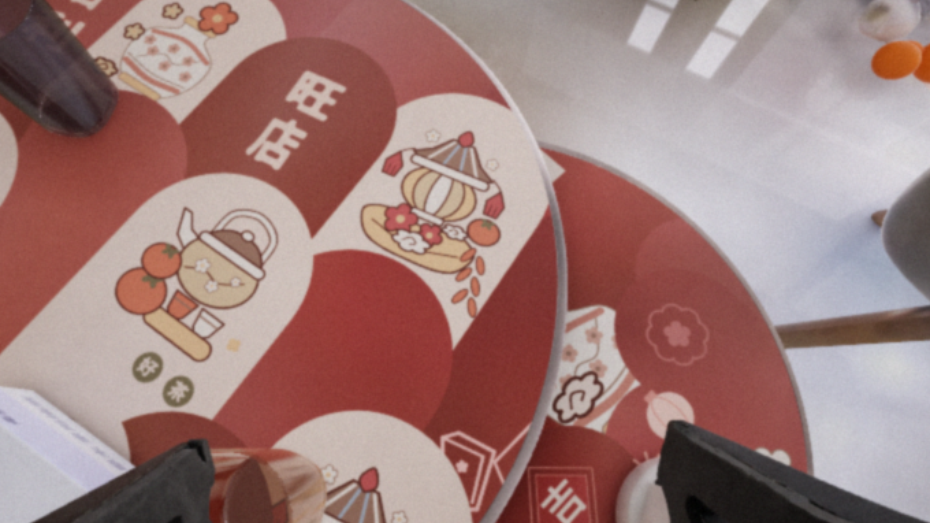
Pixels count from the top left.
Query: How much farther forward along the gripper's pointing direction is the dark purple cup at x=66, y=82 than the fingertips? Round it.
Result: 11 in from the fingertips.
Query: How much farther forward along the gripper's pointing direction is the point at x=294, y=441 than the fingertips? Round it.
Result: 6 in from the fingertips.
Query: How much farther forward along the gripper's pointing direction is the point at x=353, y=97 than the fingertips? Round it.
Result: 13 in from the fingertips.
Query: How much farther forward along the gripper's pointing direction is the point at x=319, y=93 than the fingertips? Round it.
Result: 13 in from the fingertips.
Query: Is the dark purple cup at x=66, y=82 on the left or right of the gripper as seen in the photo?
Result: It's left for the dark purple cup at x=66, y=82.
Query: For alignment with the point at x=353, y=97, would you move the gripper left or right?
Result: Left, that's it.
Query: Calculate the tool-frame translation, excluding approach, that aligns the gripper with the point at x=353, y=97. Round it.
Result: Shift 2 in to the left and 2 in up.
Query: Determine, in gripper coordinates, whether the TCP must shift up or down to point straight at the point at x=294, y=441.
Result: For pointing at the point at x=294, y=441, the required vertical shift in the gripper frame is down.
